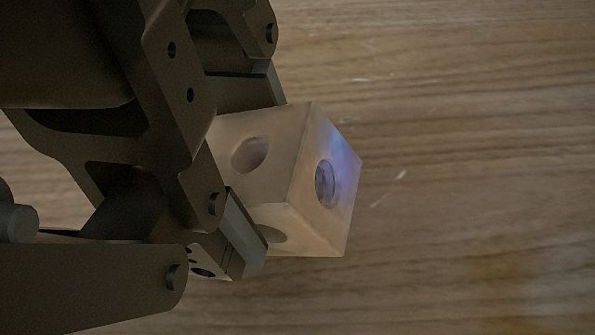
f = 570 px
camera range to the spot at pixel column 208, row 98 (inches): 3.8
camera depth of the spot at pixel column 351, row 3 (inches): 11.4
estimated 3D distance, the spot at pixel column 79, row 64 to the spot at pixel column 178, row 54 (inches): 0.7
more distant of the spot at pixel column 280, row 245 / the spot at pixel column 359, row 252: spot at pixel column 359, row 252
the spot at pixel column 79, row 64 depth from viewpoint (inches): 2.9
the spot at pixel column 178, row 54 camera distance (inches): 3.4
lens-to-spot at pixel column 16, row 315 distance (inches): 2.6
